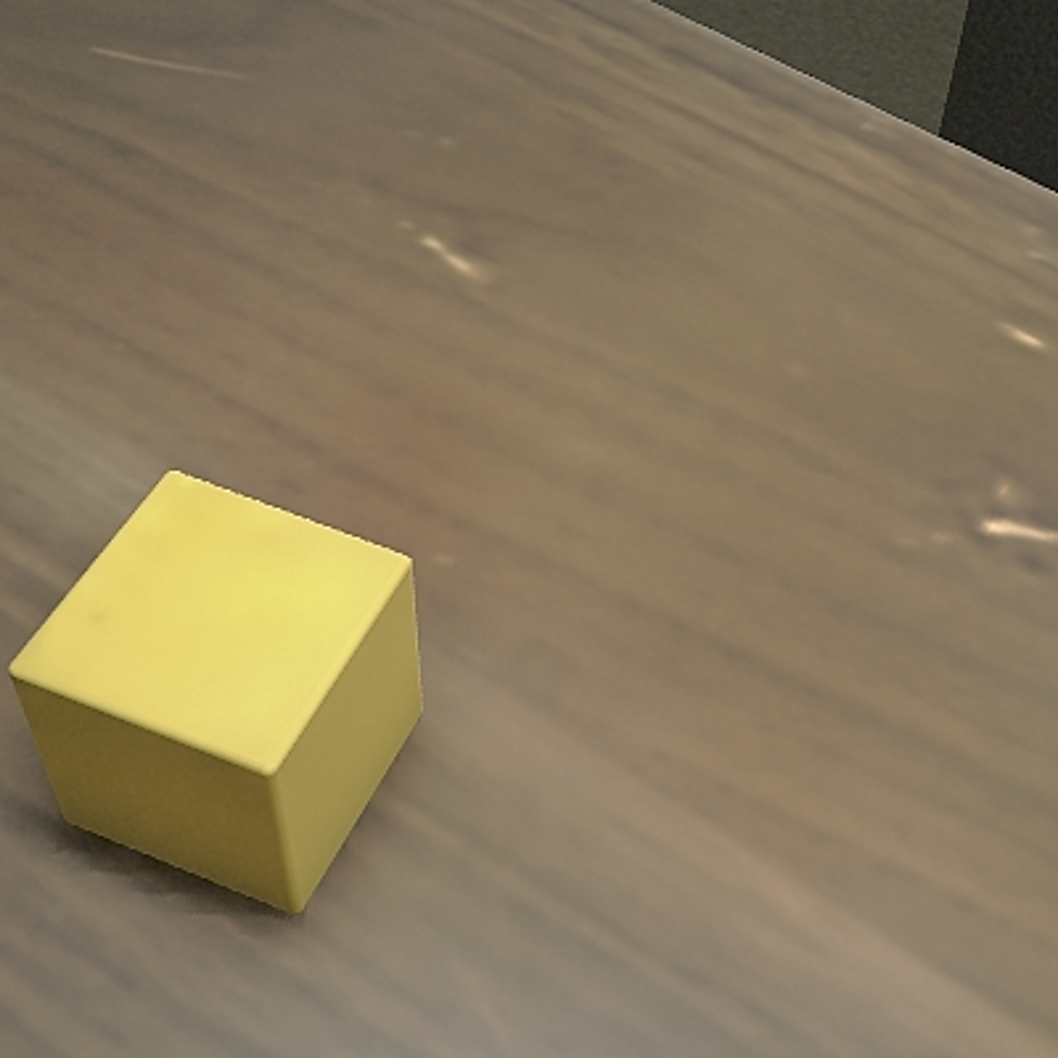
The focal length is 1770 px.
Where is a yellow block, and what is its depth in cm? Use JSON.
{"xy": [202, 691], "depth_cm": 14.4}
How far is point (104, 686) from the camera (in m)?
0.144
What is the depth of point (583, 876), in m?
0.165
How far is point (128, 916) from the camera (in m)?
0.158
